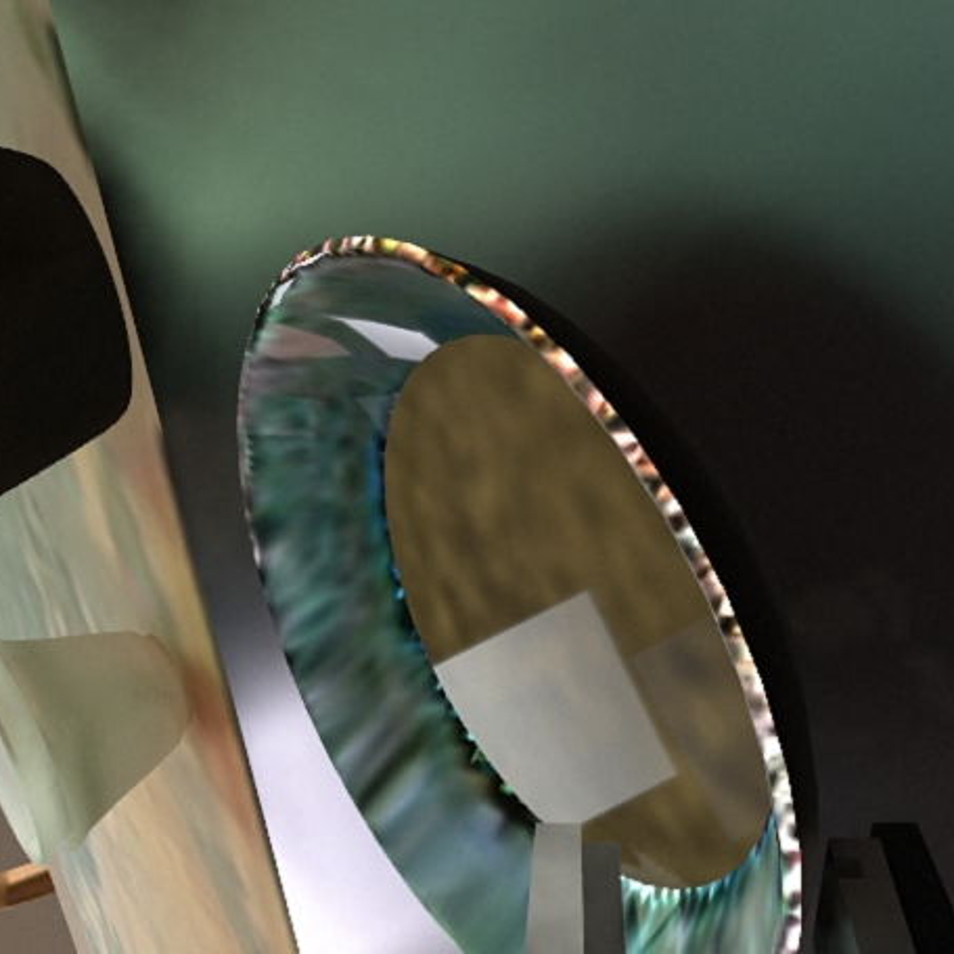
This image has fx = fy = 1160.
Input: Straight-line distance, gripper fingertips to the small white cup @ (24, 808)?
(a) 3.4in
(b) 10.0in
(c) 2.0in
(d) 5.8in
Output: b
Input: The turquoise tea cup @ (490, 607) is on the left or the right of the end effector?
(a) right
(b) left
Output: b
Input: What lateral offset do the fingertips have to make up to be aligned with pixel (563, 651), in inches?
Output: 0.5in left
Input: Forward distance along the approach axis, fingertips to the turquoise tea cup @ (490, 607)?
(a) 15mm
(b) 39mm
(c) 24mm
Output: b
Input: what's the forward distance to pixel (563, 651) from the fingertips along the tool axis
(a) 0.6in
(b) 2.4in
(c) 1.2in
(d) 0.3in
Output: c
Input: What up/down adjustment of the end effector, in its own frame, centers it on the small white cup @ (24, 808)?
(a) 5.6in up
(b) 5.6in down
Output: b
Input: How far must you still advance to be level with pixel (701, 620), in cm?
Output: 1.6cm
